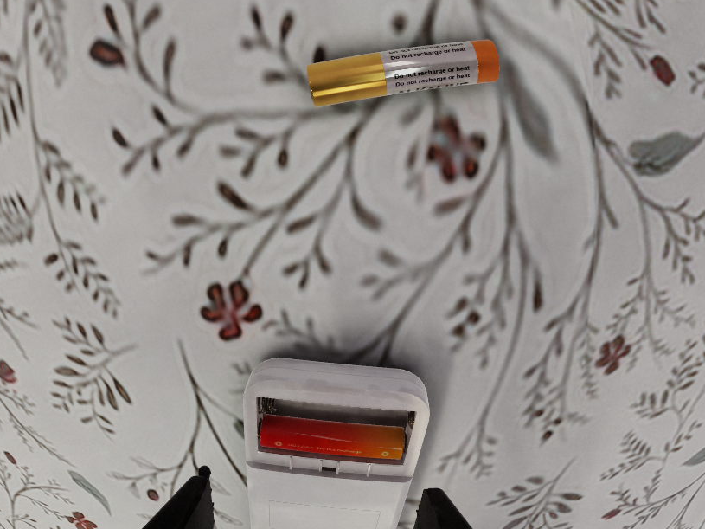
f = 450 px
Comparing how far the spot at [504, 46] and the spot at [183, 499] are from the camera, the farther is the spot at [504, 46].
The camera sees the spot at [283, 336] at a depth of 5.1 inches.
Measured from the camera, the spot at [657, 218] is 4.6 inches away.
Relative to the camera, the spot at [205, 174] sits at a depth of 4.4 inches.
